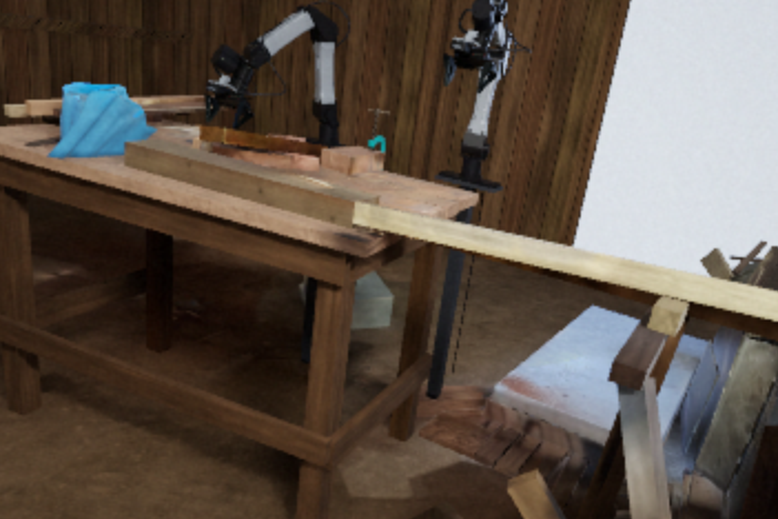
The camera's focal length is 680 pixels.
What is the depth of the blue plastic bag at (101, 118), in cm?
181.6
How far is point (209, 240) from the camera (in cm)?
160.2
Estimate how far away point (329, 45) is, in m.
2.23
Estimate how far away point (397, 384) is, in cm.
200.6
